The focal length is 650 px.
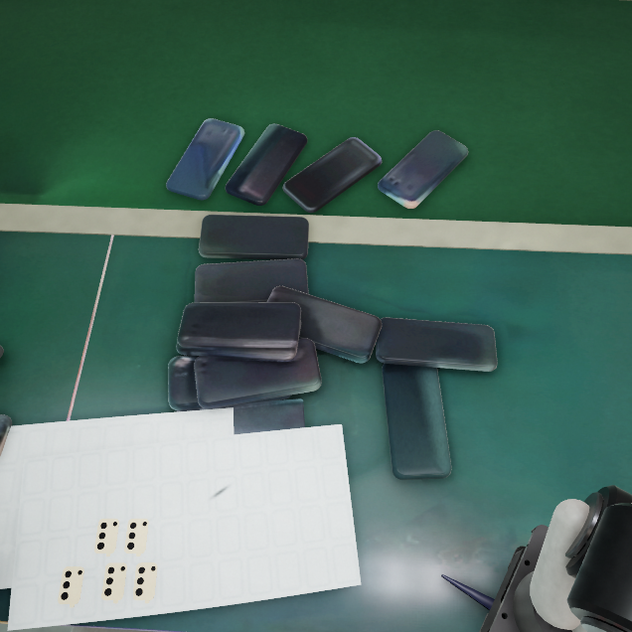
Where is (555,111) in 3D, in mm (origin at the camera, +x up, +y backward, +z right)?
(258, -821, 304)

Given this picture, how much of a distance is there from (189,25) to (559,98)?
508 mm

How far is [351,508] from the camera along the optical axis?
1.900 feet

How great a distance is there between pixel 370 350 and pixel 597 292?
258 millimetres

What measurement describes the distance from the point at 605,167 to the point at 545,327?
244mm

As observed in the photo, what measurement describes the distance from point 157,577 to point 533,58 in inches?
30.57

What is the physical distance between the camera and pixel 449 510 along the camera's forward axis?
1.909 ft

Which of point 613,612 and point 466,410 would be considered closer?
point 613,612

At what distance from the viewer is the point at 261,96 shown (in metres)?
0.832

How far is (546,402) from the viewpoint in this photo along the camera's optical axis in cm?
63.1

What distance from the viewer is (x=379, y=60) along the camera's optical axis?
0.866 metres

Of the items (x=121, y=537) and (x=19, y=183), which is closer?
(x=121, y=537)

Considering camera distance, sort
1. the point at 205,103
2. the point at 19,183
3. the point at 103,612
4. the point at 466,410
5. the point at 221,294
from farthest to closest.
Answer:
the point at 205,103 → the point at 19,183 → the point at 221,294 → the point at 466,410 → the point at 103,612

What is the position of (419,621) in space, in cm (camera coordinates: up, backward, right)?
(-25.3, -53.8, 8.6)

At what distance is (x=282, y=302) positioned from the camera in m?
0.655

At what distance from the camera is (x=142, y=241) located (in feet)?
2.364

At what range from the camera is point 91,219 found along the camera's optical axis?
733 mm
